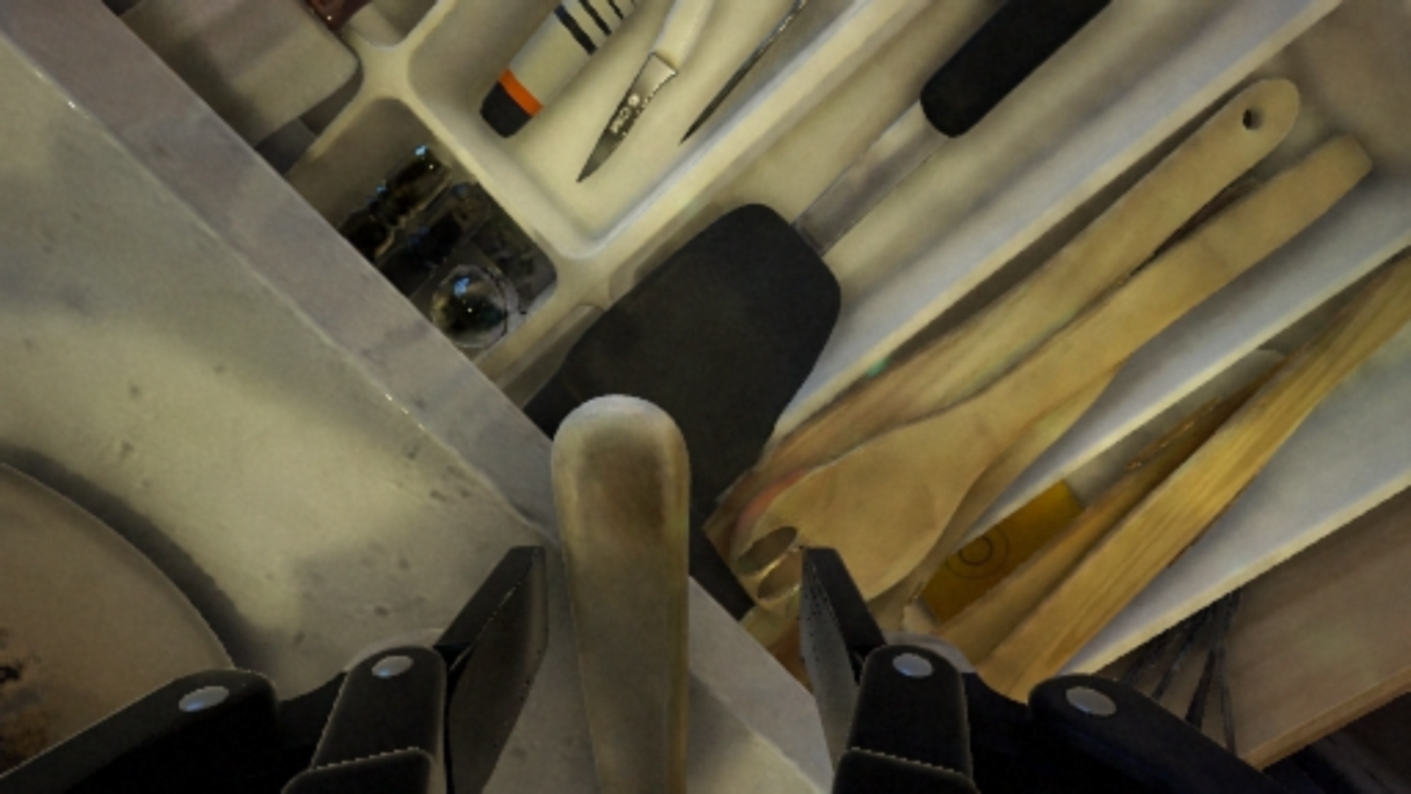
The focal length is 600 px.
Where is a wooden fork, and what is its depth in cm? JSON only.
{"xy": [852, 508], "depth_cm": 24.3}
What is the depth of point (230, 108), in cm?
18.9
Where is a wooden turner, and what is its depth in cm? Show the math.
Location: (1274, 114)
Edges: (714, 542), (1297, 94)
Span in the image = √((1297 − 714)² + (542 − 94)²) = 735 px
Physical span ≈ 29.5 cm
Depth = focal length × physical span ÷ span in the image = 600 × 29.5 ÷ 735 = 24.1 cm
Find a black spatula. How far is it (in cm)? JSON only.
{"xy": [778, 312], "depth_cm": 24.9}
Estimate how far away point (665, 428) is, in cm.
11.5
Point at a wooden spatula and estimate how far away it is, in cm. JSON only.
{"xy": [1208, 494], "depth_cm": 26.4}
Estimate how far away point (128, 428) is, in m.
0.12
